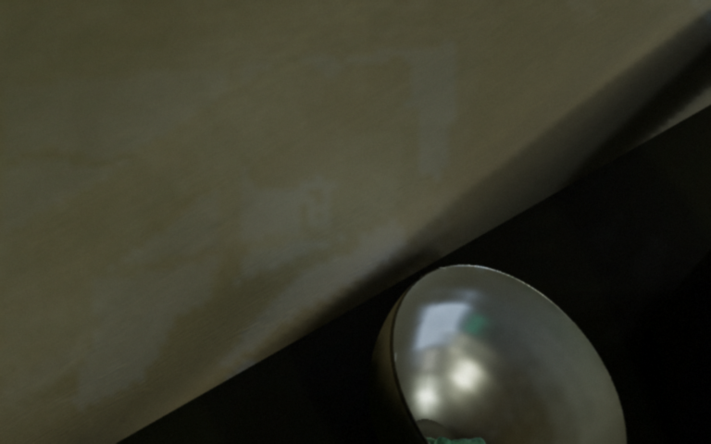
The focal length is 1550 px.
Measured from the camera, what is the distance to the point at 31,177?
28.0cm

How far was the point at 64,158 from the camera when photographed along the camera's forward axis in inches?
11.14

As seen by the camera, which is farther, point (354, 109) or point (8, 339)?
point (354, 109)

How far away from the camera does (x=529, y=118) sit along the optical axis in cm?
58.1

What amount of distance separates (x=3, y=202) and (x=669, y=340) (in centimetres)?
56.5

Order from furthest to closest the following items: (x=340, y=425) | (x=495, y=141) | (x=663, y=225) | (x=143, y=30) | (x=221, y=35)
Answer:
(x=663, y=225)
(x=340, y=425)
(x=495, y=141)
(x=221, y=35)
(x=143, y=30)

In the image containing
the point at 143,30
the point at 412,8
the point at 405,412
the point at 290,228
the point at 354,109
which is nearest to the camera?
the point at 143,30

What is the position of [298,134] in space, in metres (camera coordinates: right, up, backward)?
(-0.014, 0.021, -0.378)

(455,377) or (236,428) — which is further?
(455,377)

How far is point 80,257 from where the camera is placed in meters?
0.346

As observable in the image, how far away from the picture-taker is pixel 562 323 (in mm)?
704

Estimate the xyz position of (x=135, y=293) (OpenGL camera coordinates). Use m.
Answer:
(-0.058, -0.019, -0.411)

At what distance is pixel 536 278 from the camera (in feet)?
2.634

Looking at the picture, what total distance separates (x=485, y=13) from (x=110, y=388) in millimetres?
189

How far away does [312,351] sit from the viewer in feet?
2.263

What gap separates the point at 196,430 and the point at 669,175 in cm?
40.3

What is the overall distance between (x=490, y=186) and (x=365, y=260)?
0.079 metres

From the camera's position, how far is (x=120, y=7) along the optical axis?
0.240 meters

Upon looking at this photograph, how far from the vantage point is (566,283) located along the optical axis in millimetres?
814

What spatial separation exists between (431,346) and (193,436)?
12.9 centimetres

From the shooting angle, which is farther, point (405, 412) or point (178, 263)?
point (405, 412)

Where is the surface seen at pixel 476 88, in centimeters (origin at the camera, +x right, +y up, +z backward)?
(3.7, 4.0, -46.9)

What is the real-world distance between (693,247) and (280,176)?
53.8 centimetres
